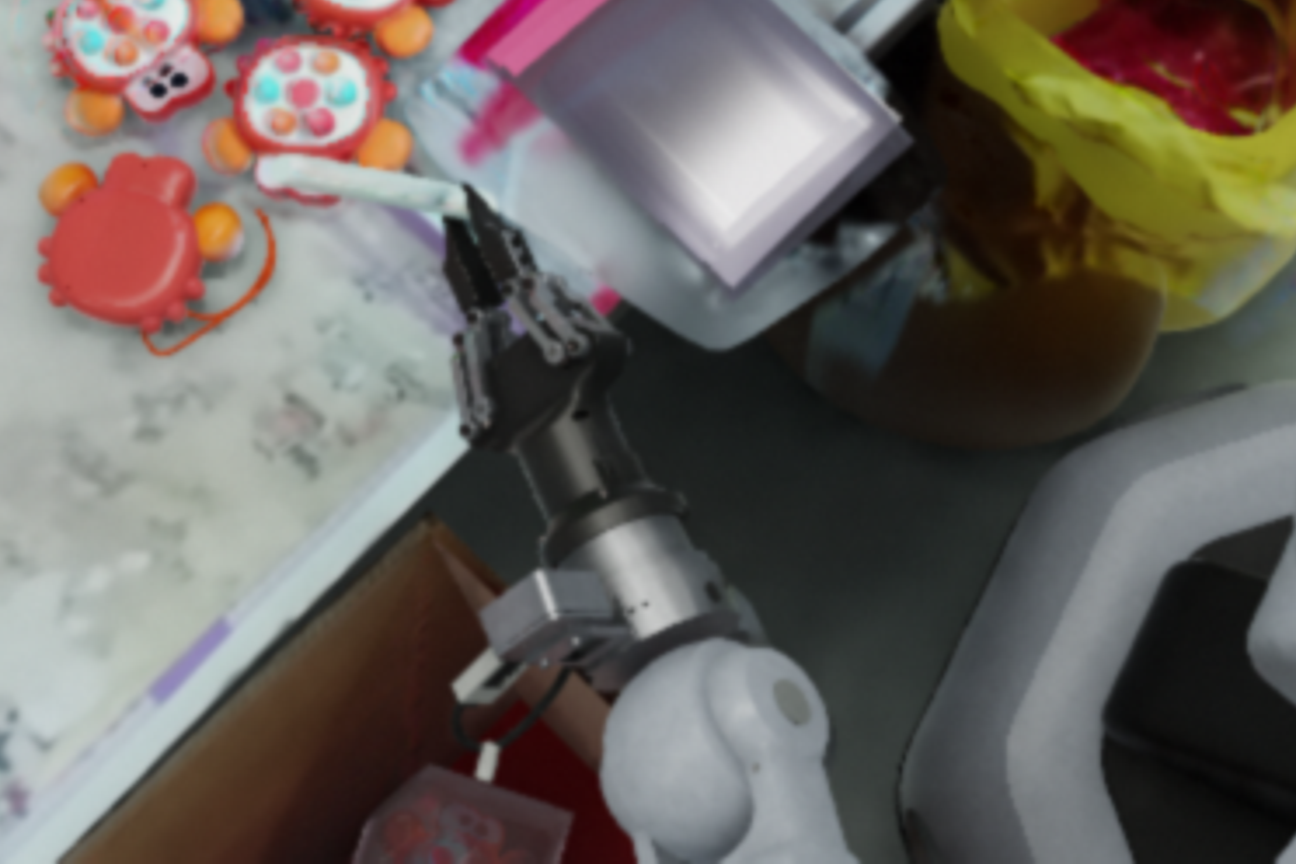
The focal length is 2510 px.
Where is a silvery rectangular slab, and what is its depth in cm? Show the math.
Location: (660, 74)
Endpoints: (603, 0), (825, 222)
Size in pixels = √((825 - 603)² + (222 - 0)²) = 314 px
Real size ≈ 18.2 cm
Distance = focal length × real size / size in pixels = 2510 × 18.2 / 314 = 145.5 cm
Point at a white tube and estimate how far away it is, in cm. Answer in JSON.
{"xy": [318, 172], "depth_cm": 114.5}
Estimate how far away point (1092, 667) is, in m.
1.708
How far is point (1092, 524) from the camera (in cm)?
175.5
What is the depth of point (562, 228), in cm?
136.8
